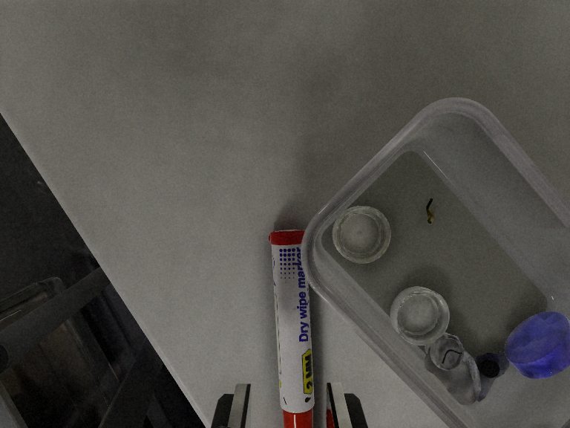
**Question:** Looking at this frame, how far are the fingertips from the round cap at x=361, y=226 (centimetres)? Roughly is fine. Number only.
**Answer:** 10

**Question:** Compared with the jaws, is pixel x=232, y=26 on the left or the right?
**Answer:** left

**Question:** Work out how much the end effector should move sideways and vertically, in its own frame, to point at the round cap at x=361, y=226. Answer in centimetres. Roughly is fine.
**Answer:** 4 right, 7 up

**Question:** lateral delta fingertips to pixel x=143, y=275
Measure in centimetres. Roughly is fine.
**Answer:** 8 left

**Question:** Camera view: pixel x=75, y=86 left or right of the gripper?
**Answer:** left

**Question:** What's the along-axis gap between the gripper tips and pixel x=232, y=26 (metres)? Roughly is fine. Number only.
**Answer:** 0.06

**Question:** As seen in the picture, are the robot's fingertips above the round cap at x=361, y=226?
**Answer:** no

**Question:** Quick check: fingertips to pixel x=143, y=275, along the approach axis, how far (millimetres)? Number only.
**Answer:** 47

